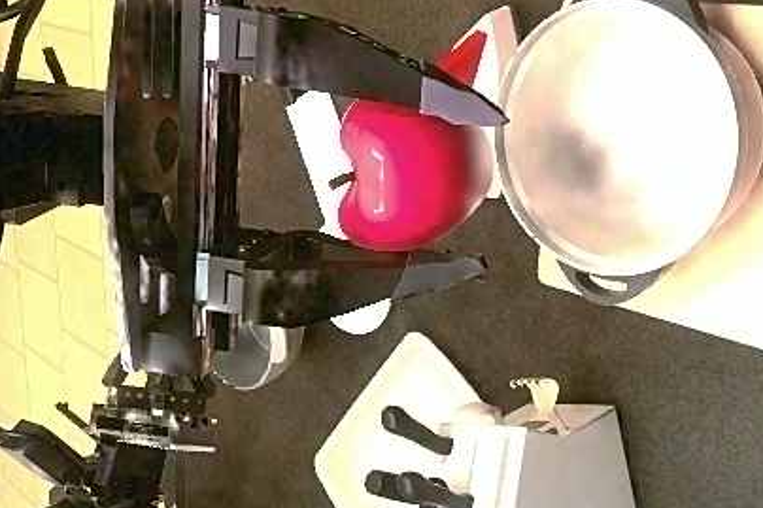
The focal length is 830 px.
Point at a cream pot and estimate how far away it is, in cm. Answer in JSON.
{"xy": [633, 178], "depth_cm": 40.0}
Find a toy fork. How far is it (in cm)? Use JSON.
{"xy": [544, 389], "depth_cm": 51.9}
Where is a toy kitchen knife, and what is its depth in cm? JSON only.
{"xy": [418, 486], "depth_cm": 45.8}
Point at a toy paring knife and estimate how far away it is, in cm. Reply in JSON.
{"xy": [393, 416], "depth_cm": 48.4}
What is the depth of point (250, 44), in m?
0.25
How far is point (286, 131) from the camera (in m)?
0.74
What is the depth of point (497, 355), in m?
0.63
